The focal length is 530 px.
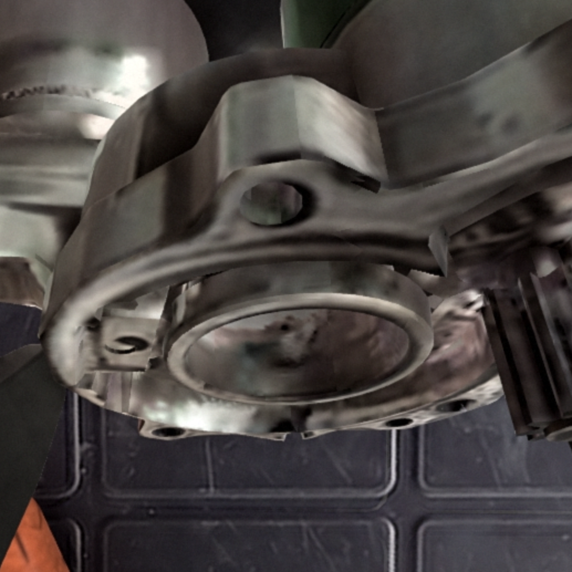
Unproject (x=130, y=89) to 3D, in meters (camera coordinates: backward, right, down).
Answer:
(-0.091, -0.026, -0.032)

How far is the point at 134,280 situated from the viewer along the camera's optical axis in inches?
2.39

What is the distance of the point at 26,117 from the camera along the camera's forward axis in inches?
3.31

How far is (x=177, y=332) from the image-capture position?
75mm

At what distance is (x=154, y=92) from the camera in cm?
7.5

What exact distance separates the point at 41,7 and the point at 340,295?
0.076 meters

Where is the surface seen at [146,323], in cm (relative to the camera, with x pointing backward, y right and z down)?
(-7.4, -2.0, 0.5)

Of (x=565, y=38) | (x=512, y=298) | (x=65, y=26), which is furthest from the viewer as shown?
(x=65, y=26)

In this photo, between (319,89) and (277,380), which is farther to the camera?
(277,380)

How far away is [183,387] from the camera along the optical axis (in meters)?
0.111

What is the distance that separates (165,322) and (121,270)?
1.9cm

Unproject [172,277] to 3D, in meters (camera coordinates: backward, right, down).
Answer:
(-0.061, -0.013, -0.001)

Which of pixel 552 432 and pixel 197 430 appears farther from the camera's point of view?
pixel 197 430

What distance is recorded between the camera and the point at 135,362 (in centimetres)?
8.5

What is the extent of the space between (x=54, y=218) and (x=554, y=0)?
0.220 ft

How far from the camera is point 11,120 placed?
0.084 meters

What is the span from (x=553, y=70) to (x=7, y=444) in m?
0.076

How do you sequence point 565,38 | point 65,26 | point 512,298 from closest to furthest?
point 565,38 < point 512,298 < point 65,26

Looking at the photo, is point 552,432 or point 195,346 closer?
point 552,432

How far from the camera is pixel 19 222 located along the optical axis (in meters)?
0.077

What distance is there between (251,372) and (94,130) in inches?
1.98

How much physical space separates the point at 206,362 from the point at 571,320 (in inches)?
2.27

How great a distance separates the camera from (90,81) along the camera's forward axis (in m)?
0.088
